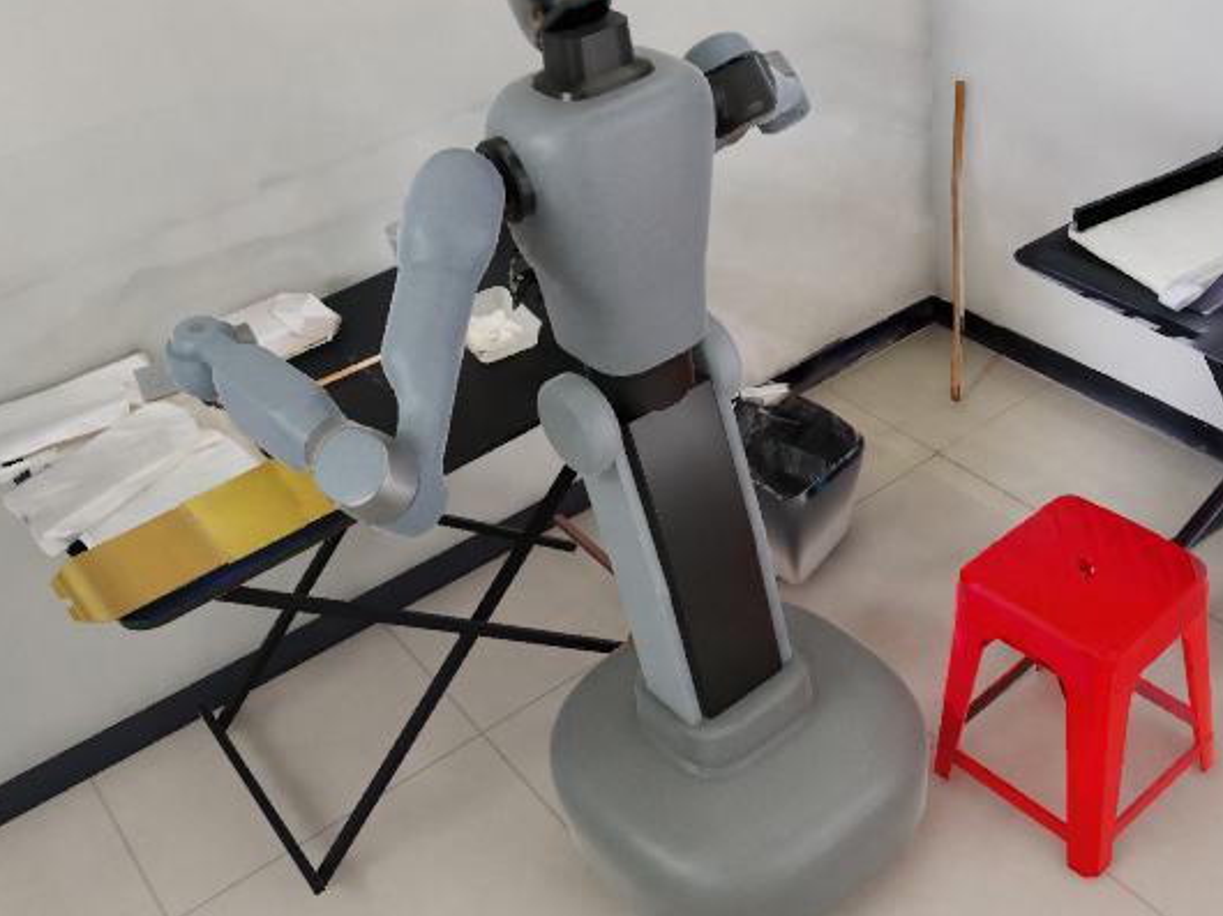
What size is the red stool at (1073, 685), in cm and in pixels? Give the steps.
Actual size ≈ 50.6 cm
Edges: (997, 793), (1174, 544)
Size in the image = √((1174 − 997)² + (793 − 544)²) = 305 px
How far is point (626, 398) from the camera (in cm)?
182.9
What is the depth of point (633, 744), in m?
2.150
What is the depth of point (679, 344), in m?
1.800
